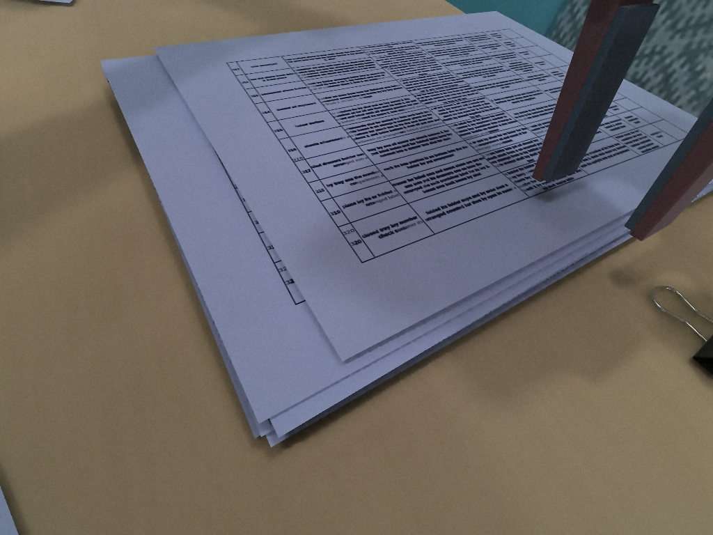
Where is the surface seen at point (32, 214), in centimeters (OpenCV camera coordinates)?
(-12.8, -2.1, 14.7)

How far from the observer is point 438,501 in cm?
10.2

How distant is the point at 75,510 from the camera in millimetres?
92

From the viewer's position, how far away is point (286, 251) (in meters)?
0.13

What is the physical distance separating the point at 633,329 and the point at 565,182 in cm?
7.1

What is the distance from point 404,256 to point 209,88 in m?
0.14

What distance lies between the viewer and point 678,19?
0.78 m

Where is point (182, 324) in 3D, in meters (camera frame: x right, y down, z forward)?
(-0.059, 0.019, 0.126)

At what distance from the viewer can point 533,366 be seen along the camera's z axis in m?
0.13

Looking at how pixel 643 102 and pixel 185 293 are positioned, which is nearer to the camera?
pixel 185 293

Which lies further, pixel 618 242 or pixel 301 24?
pixel 301 24

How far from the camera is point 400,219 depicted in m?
0.15

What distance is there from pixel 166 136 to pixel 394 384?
0.475 feet

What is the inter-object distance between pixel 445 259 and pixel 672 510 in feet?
0.32

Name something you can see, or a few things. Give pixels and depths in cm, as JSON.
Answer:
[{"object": "black binder clip", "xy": [702, 356], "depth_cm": 13.4}, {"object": "paper sheet", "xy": [336, 389], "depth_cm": 10.6}]

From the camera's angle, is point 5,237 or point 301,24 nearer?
point 5,237

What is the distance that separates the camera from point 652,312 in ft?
0.50

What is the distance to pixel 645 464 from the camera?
114 mm
